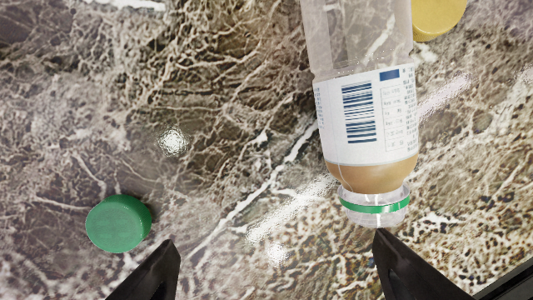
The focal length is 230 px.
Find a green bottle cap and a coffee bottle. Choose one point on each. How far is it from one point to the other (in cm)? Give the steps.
Green bottle cap: pixel (126, 218), depth: about 15.9 cm
Coffee bottle: pixel (356, 107), depth: about 11.4 cm
Offset in the image plane: about 15.5 cm
Depth offset = 15.9 - 11.4 = 4.5 cm
Distance = sqrt(offset in the image plane^2 + depth offset^2) = sqrt(15.5^2 + 4.5^2) = 16.1 cm
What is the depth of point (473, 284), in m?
0.20
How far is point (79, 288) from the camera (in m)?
0.18
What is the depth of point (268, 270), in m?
0.19
